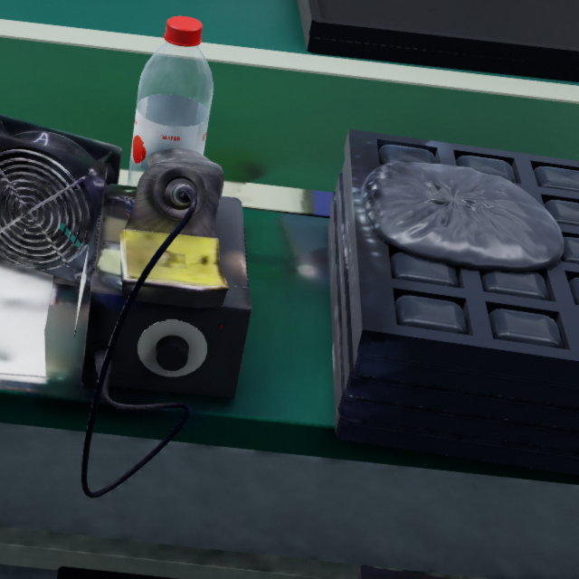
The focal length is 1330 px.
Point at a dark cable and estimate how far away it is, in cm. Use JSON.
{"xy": [99, 357], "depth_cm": 101.5}
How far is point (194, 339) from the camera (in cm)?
102.0
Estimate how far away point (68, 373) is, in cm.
106.4
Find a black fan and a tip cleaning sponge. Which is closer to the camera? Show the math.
Black fan: pixel (42, 196), depth ~ 114.6 cm
Tip cleaning sponge: pixel (198, 262), depth ~ 101.6 cm
Comparison: 101.6 < 114.6
Answer: tip cleaning sponge
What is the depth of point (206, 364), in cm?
103.2
